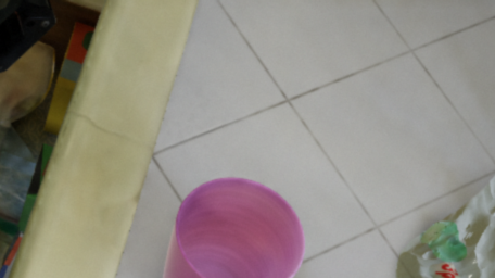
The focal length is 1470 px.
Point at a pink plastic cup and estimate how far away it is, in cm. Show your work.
Location: (220, 250)
Edges: (168, 246), (292, 277)
Size in pixels = sqrt((292 - 168)^2 + (277 - 246)^2) = 128 px
Actual size: about 7.2 cm
Distance = focal length * actual size / size in pixels = 1470 * 7.2 / 128 = 82.7 cm
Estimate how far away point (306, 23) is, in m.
1.025
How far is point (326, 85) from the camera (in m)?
1.001
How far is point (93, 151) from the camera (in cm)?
91.3
